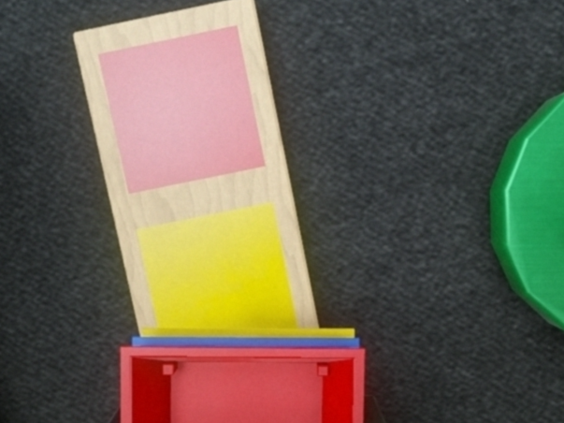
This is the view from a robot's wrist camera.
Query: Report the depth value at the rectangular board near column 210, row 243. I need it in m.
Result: 0.158
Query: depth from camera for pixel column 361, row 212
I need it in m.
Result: 0.166
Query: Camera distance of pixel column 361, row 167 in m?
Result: 0.165
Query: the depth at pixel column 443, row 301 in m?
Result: 0.167
